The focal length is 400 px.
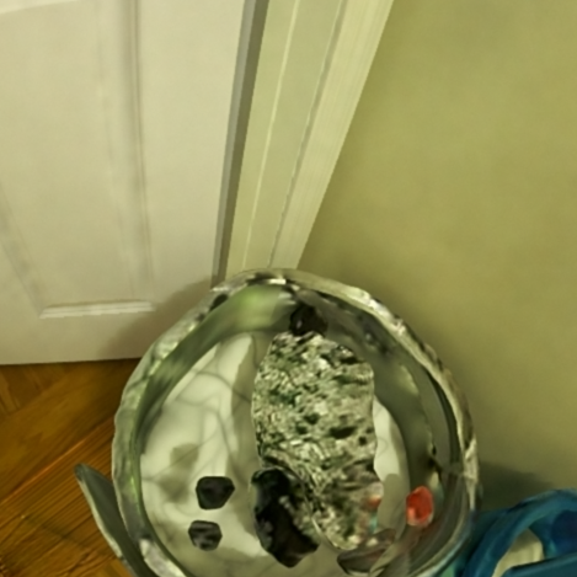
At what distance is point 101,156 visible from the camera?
1.418 feet

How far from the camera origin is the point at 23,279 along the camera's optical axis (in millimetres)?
578

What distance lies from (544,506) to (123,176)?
2.327ft

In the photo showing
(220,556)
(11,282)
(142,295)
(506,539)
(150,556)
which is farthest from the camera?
(142,295)

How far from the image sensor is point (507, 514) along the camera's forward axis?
408 millimetres

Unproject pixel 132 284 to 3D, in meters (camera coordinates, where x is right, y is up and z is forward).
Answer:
(-0.275, 0.008, 0.662)

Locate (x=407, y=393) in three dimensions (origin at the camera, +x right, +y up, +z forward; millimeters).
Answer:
(185, -157, 574)

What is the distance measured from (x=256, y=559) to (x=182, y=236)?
0.483 m

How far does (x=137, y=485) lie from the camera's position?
0.472 meters

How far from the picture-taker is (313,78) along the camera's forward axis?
1.201 ft

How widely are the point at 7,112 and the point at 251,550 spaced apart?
626mm

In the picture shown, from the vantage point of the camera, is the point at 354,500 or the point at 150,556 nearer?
the point at 150,556

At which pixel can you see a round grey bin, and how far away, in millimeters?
[266,297], 580 millimeters

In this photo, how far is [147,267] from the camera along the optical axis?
64.1 cm

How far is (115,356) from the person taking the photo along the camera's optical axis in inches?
33.86

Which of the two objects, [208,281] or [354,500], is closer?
[354,500]

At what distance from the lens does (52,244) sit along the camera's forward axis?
1.727 ft

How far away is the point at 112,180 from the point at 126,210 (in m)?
0.065
